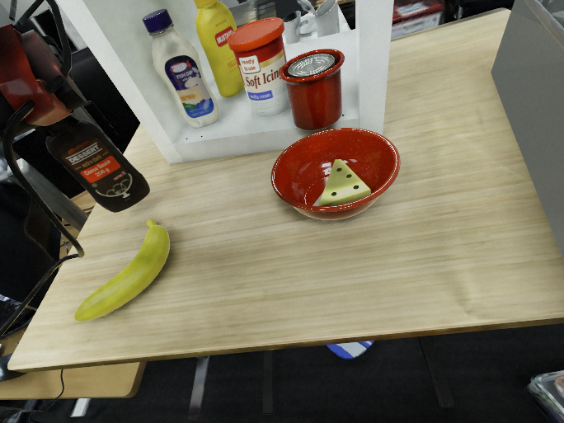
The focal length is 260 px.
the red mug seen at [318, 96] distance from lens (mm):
395
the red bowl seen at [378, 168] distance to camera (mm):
365
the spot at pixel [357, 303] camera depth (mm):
262
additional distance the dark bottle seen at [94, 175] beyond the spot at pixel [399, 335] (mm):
151
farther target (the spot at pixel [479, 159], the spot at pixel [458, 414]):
spot at pixel [458, 414]
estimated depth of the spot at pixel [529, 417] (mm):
842
